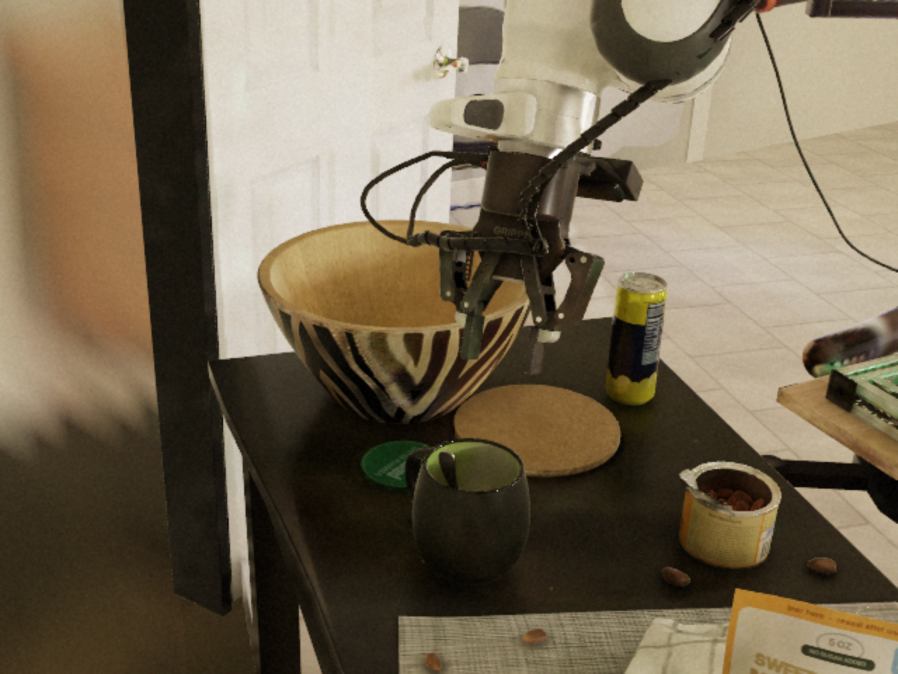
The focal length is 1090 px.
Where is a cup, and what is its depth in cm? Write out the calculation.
Pixel: (480, 513)
Edges: (460, 438), (481, 584)
Size in pixels = sqrt((481 - 460)**2 + (584 - 438)**2) = 148 px
Physical size ~ 12.9 cm
Depth = focal length * physical size / size in pixels = 1090 * 12.9 / 148 = 95.0 cm
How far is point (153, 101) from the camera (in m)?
1.608
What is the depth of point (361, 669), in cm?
86.3
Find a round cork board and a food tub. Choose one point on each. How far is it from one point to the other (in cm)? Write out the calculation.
Round cork board: at (568, 445), depth ~ 115.5 cm
Food tub: at (724, 537), depth ~ 97.5 cm
Gap across the image ~ 13.6 cm
Depth gap = 115.5 - 97.5 = 18.0 cm
Straight-line distance = sqrt(gap across the image**2 + depth gap**2) = sqrt(13.6**2 + 18.0**2) = 22.6 cm
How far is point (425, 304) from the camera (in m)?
1.337
